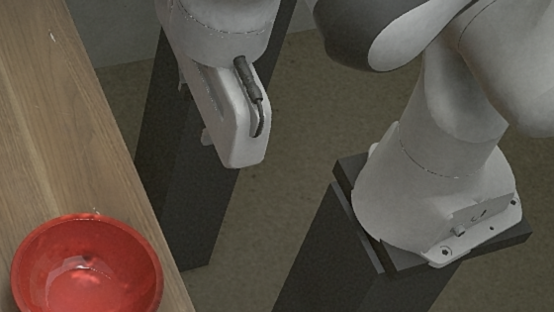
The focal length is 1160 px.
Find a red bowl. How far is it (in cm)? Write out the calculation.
Position in the image: (74, 265)
Opposite edges: (10, 279), (164, 279)
Size in pixels = 164 - 10 = 154 px
Real size ≈ 16.7 cm
Depth = focal length · real size / size in pixels = 1160 · 16.7 / 154 = 125.8 cm
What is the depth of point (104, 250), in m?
1.329
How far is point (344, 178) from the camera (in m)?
1.457
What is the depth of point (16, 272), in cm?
124.9
